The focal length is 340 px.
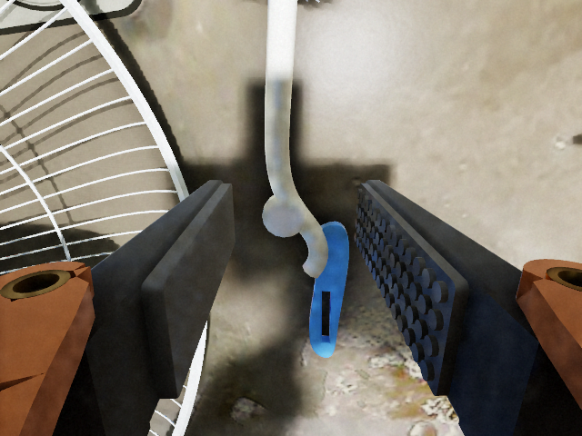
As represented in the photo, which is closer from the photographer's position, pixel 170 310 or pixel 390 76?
pixel 170 310

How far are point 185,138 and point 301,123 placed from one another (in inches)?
2.36

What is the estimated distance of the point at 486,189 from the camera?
0.173m

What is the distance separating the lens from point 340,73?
0.157 meters

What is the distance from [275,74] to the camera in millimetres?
135

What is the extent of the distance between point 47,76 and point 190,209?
5.83 inches

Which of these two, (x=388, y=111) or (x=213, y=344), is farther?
(x=213, y=344)

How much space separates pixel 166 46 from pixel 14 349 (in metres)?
0.164

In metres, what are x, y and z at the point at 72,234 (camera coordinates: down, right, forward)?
(0.010, -0.127, 0.197)

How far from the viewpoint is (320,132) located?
0.168m

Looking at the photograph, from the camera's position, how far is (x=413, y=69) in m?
0.155

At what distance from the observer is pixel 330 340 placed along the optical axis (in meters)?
0.193

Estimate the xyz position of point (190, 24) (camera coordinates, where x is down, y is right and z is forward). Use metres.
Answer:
(-0.088, -0.046, 0.154)

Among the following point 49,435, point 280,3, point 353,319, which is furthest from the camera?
point 353,319

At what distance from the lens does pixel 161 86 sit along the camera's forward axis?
0.164 metres

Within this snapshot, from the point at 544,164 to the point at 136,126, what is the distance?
205 millimetres

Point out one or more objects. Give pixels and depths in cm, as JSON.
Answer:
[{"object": "white electric fan", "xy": [98, 42], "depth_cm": 13.2}]

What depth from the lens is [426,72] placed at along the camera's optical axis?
15.5 cm
